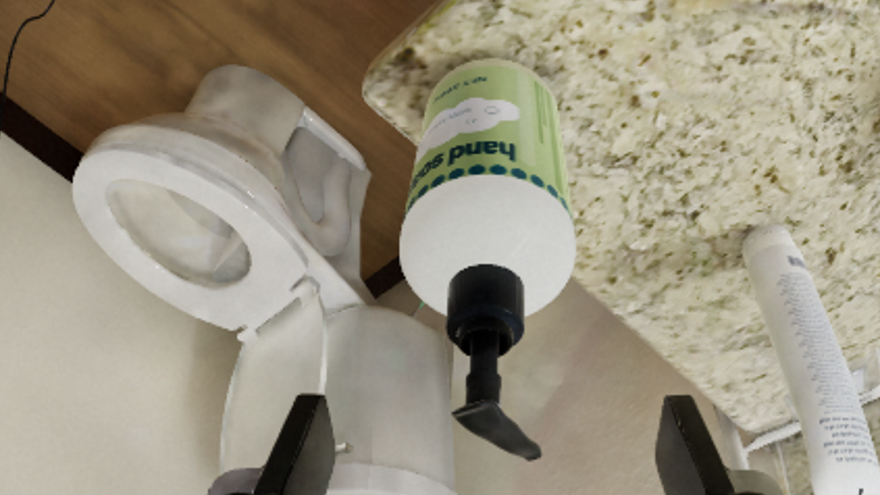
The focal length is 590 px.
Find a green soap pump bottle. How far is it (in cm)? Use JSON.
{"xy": [502, 129], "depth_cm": 22.5}
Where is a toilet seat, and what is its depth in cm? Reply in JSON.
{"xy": [269, 267], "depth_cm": 96.0}
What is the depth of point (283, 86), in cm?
116.6
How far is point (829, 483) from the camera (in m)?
0.239
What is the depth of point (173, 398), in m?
1.204
